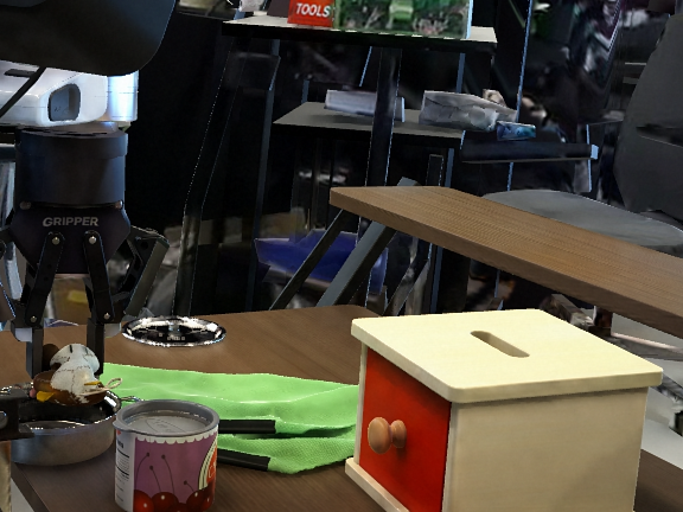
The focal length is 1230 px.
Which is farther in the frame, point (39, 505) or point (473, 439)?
point (39, 505)

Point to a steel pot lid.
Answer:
(145,332)

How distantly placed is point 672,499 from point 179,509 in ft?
1.117

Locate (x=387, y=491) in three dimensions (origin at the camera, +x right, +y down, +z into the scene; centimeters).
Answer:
(3.0, 15.4, 80.4)

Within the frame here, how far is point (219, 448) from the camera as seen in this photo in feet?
2.812

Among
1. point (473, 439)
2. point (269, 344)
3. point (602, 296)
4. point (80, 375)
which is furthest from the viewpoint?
point (269, 344)

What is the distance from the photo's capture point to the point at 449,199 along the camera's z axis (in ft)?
4.075

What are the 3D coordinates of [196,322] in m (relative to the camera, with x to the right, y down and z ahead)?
(-0.142, 0.065, 1.193)

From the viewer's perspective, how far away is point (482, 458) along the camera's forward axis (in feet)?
2.390

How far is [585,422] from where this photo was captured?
0.753 m

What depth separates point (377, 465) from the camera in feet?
2.674

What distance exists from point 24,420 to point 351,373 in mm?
300

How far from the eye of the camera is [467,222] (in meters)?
1.122

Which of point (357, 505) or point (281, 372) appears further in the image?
point (281, 372)

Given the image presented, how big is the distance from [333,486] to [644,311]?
248 mm

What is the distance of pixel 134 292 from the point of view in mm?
853

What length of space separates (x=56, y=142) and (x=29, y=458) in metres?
0.214

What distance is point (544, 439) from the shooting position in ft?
2.441
